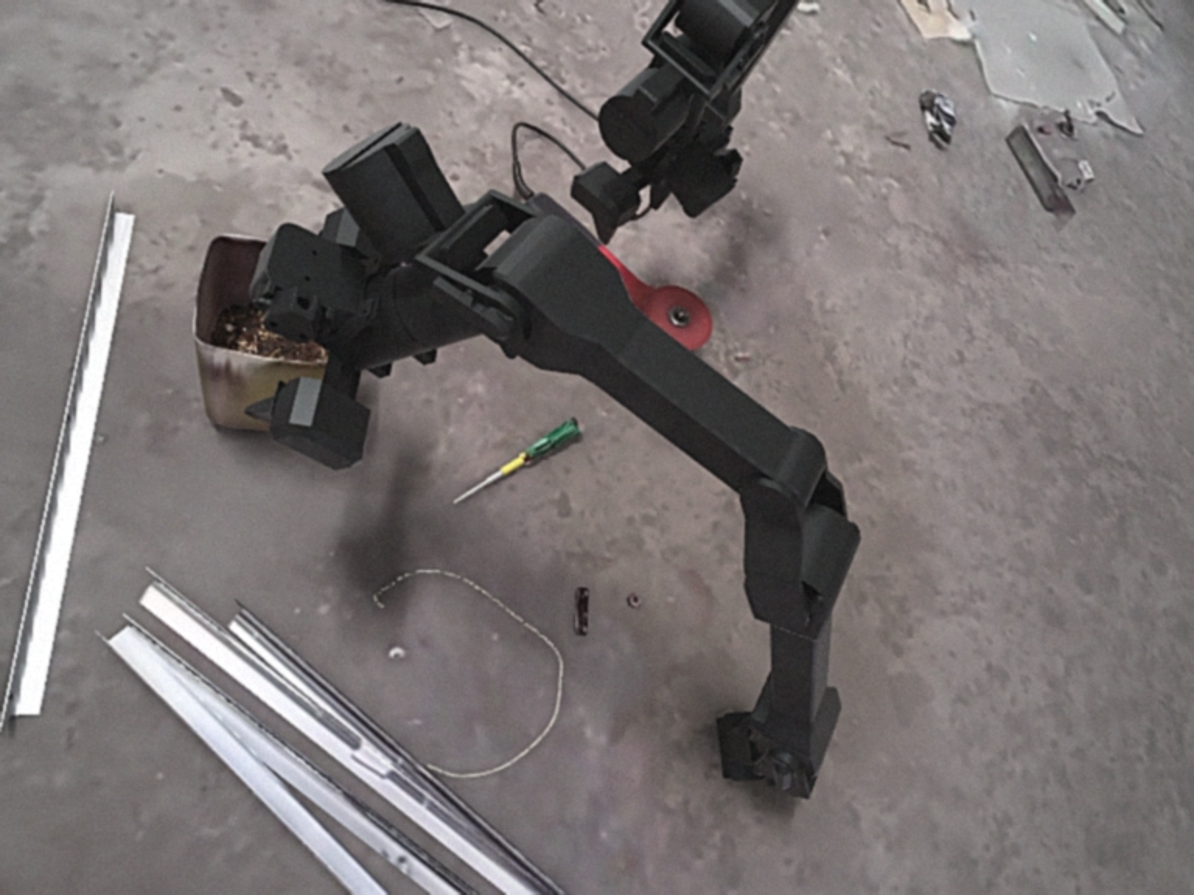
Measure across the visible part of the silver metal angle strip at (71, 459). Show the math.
Physical size ≈ 47.5 cm
Opposite edges: (21, 714), (121, 213)
Size in pixels = √((121 − 21)² + (714 − 213)²) = 511 px
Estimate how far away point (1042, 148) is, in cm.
152.7
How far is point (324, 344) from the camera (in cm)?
49.0
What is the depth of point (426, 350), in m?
0.498
